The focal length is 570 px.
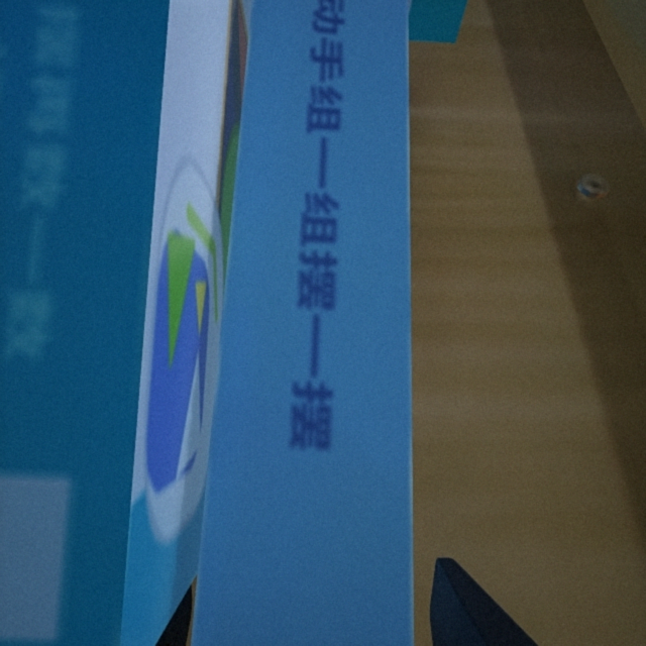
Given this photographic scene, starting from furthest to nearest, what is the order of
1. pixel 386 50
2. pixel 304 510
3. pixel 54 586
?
pixel 386 50 > pixel 304 510 > pixel 54 586

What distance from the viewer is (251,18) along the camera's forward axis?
9.0cm

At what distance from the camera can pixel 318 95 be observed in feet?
0.283

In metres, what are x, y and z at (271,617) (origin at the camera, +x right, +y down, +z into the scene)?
(-0.006, 0.034, 0.065)

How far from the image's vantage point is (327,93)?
0.086m

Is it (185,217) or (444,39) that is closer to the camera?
(185,217)

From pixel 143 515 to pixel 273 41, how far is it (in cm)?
7.2

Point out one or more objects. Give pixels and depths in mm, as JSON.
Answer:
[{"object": "blue geometry box", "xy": [279, 437], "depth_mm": 71}]

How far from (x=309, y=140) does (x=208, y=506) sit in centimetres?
5.3

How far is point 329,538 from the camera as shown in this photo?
0.068 meters

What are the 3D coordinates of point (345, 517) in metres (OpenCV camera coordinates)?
(0.003, 0.023, 0.068)

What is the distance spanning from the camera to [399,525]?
0.224 feet

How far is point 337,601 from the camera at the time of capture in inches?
2.58

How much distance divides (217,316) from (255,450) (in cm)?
2.7

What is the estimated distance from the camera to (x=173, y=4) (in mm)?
56

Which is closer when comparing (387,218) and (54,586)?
(54,586)

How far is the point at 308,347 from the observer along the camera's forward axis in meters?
0.074
